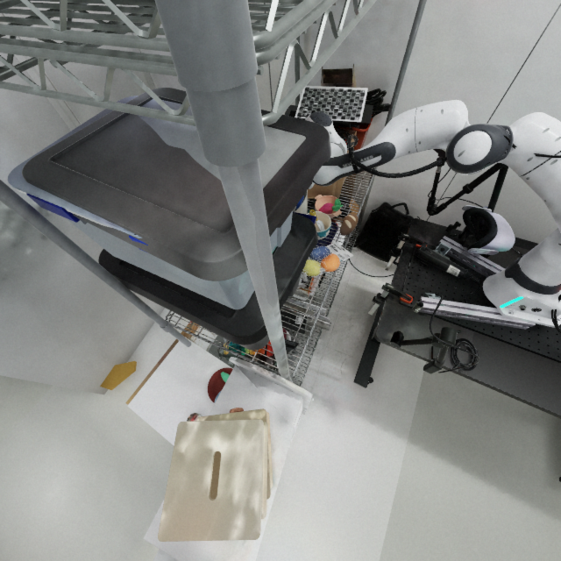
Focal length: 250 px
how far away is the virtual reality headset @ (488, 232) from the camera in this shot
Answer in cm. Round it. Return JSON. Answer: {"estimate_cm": 85}
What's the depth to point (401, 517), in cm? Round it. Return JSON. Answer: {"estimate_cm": 116}
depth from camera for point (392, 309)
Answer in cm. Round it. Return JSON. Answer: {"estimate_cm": 88}
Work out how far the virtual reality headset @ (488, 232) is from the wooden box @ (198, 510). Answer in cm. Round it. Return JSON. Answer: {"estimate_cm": 110}
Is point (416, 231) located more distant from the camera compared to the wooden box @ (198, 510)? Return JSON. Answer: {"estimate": true}
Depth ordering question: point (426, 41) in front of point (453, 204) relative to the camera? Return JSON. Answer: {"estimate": true}
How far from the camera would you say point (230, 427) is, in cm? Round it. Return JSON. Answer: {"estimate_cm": 47}
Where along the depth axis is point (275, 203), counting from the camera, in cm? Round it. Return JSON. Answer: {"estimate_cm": 42}
